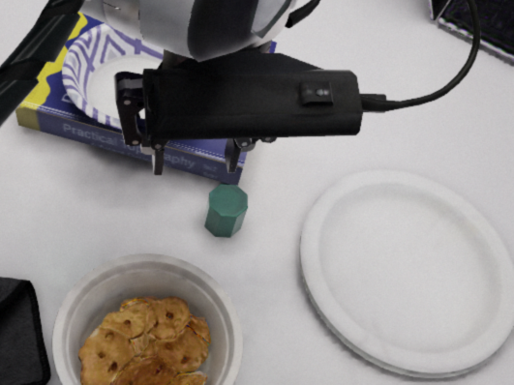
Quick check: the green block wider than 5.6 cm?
No.
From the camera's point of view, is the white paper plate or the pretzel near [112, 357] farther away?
The white paper plate.
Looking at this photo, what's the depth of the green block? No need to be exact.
About 71 cm.
